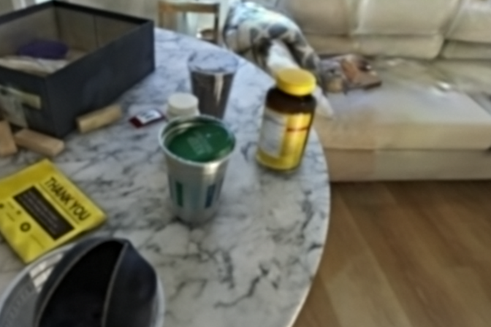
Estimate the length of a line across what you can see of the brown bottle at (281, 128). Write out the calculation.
True size ≈ 7.3 cm
Edge pixels: (260, 124), (308, 134)
Size in the image = √((308 - 260)² + (134 - 124)²) = 49 px
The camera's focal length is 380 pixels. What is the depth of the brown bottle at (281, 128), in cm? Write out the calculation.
Depth = focal length × true size / size in the image = 380 × 7.3 / 49 = 56.6 cm
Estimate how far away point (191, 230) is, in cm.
49.0
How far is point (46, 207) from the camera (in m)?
0.479
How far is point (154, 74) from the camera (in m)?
0.825
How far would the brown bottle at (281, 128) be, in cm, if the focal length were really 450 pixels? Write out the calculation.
Depth = focal length × true size / size in the image = 450 × 7.3 / 49 = 67.0 cm
